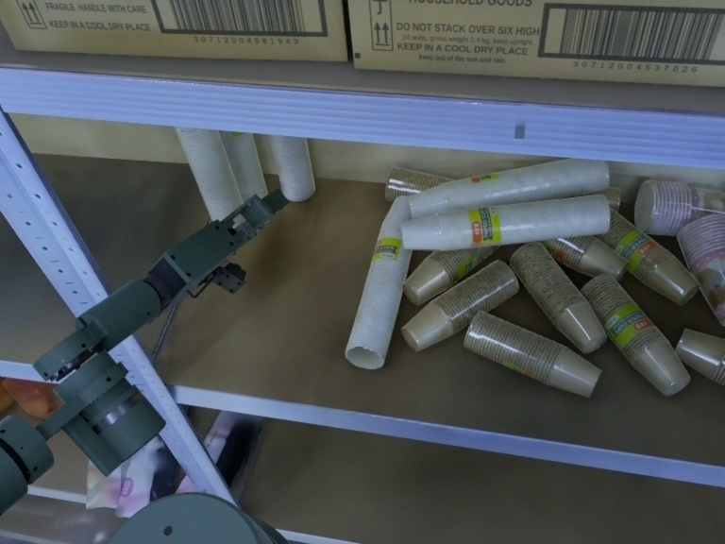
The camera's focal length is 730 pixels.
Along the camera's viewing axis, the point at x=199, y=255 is 0.75 m out.
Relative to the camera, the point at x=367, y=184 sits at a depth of 1.15 m.
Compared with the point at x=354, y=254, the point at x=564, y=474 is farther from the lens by 0.29 m.
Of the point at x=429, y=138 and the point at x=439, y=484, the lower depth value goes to the point at x=429, y=138.
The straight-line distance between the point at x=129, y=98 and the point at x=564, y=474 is 1.10 m.
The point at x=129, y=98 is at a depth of 0.56 m.
